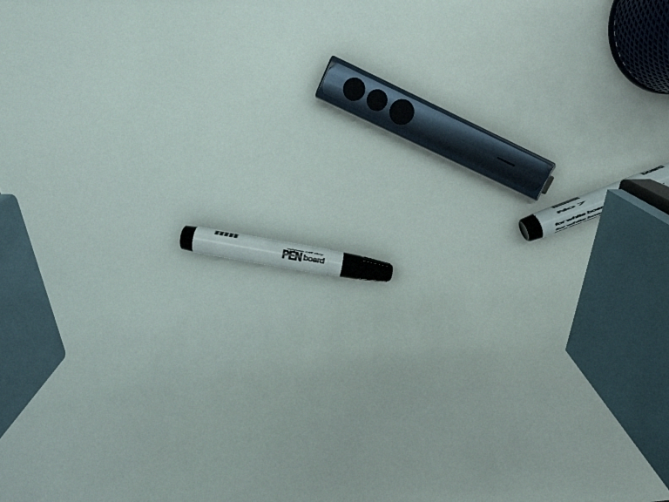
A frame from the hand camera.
sensor-to-spot at pixel 3,238 distance: 2.4 inches
sensor-to-spot at pixel 10,399 distance: 2.5 inches
sensor-to-whiteboard marker at 274,257 distance: 11.2 inches
sensor-to-spot at pixel 388,127 distance: 10.8 inches
sensor-to-dark blue-grey laser pointer at 415,121 distance: 10.7 inches
sensor-to-spot at pixel 538,188 distance: 11.1 inches
